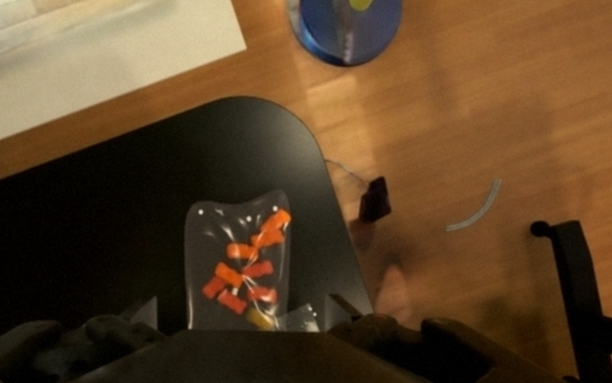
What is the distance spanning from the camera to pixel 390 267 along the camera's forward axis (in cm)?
104.7

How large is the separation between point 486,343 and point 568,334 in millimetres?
1392

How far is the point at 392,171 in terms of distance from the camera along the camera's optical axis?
3.510 feet

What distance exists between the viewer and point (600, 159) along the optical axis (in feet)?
4.023

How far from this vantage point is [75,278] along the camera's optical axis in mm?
229

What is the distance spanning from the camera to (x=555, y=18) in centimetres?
121.7

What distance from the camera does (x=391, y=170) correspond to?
106.9 cm

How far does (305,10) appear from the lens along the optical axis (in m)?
1.003

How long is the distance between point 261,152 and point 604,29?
1.386 metres

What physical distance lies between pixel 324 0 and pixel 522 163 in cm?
78.4

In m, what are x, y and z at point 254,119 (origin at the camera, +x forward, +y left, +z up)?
(0.278, 0.051, 0.059)

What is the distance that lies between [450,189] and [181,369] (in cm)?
116.7

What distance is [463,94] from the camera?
1.137 meters

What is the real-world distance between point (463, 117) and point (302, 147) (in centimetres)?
97.5

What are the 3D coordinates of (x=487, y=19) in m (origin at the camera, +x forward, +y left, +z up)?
(1.168, -0.497, 0.488)

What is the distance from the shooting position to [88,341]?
84mm

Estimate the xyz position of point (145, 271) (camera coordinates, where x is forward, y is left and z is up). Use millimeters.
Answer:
(244, 146, -72)
